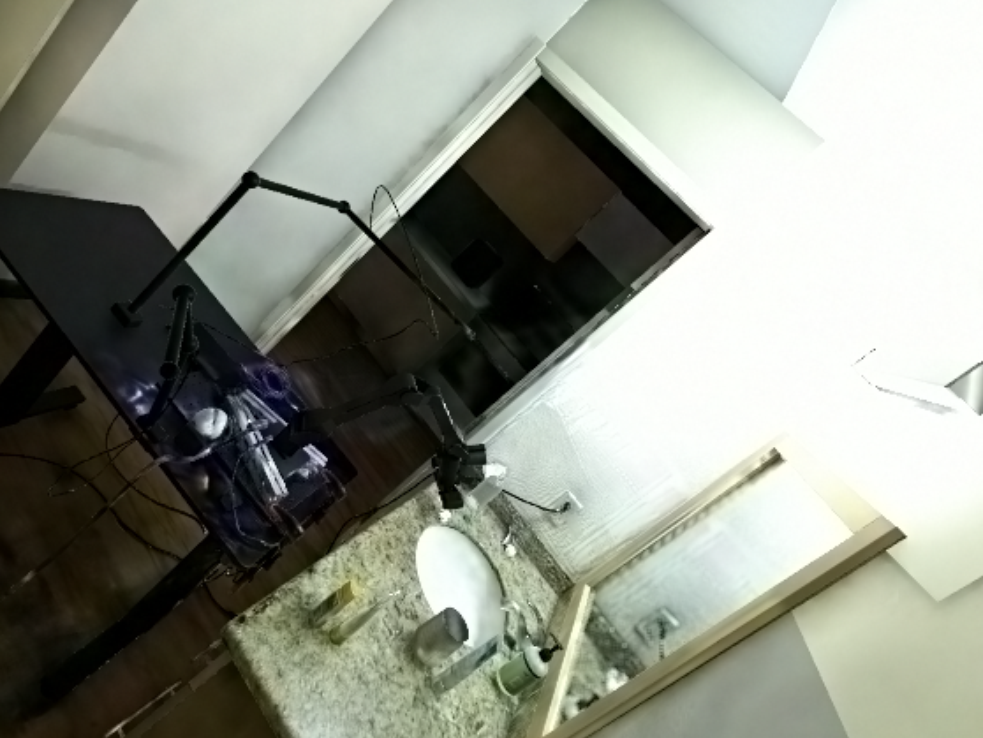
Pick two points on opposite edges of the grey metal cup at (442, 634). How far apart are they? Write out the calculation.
Physical size ≈ 13.0 cm
Edges: (416, 655), (465, 618)
Size in pixels = sqrt((465 - 416)^2 + (655 - 618)^2) = 61 px
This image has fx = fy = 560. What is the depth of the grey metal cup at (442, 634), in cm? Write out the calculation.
Depth = focal length * physical size / size in pixels = 560 * 13.0 / 61 = 119.3 cm
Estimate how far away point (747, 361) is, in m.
1.755
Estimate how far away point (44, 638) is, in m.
1.506
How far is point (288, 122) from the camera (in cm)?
241.6
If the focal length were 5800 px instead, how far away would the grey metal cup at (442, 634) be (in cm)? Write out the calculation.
Depth = focal length * physical size / size in pixels = 5800 * 13.0 / 61 = 1236.1 cm
